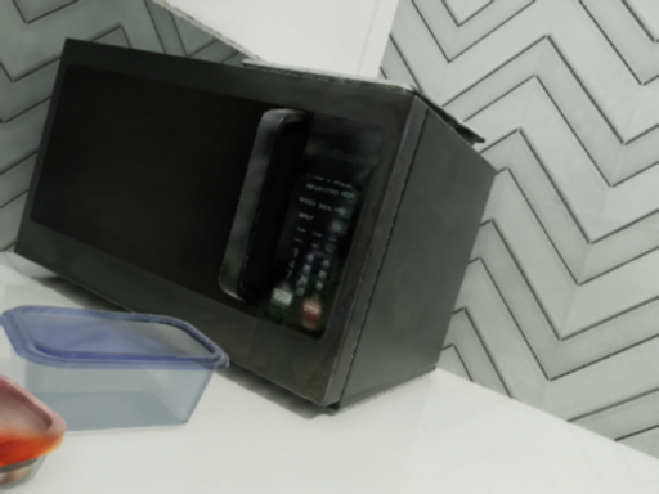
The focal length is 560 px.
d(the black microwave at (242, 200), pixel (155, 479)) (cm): 27
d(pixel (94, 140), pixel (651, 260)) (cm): 76
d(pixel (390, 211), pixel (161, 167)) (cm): 29
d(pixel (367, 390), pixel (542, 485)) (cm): 20
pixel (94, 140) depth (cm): 72
